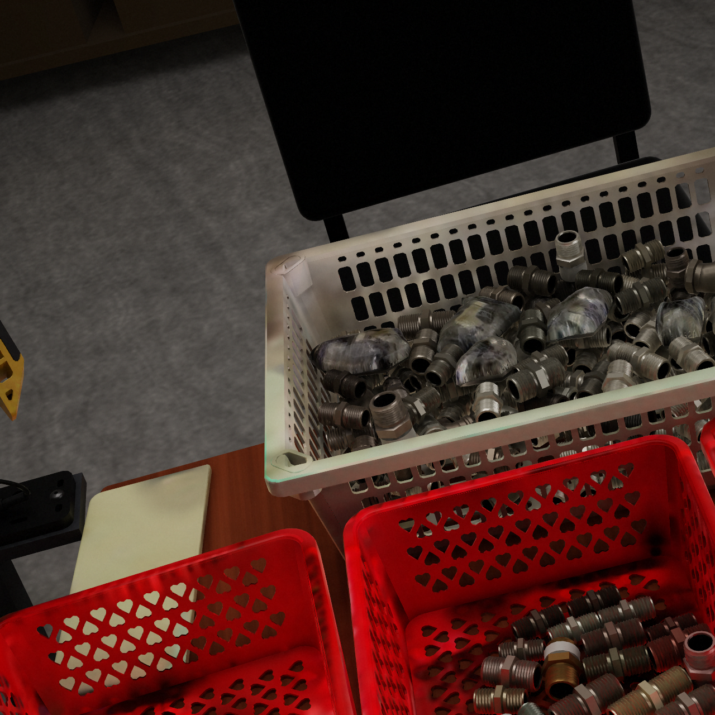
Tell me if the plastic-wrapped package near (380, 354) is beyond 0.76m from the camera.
yes

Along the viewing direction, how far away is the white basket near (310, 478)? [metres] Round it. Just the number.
1.1

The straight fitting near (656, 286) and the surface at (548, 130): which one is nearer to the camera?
straight fitting near (656, 286)

